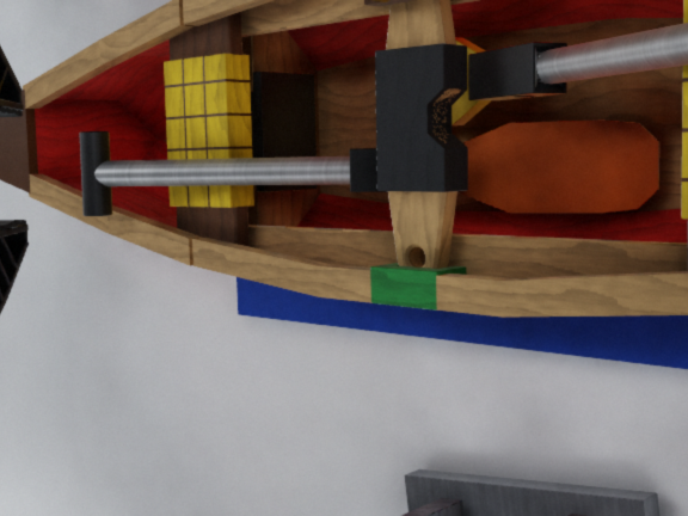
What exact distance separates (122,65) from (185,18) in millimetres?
57

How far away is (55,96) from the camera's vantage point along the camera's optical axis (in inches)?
14.04

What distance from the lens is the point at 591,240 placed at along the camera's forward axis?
229 millimetres

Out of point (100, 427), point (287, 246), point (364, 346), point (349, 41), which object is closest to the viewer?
point (287, 246)

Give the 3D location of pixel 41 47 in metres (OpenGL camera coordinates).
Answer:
(-0.142, 0.099, -0.471)

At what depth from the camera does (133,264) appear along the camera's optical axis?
43.6 cm

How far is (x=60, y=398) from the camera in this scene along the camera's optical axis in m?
0.49

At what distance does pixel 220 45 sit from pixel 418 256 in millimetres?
94

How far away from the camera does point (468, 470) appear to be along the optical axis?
318 millimetres

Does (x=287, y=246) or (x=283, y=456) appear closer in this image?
(x=287, y=246)

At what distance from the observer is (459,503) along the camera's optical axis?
30.8cm

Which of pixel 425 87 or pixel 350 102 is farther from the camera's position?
pixel 350 102

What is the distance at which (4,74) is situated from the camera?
0.18 meters

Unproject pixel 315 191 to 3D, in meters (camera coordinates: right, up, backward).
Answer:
(-0.010, 0.023, -0.342)

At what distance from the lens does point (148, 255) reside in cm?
42.7

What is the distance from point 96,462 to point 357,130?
231 mm

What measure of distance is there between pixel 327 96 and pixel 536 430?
0.13m
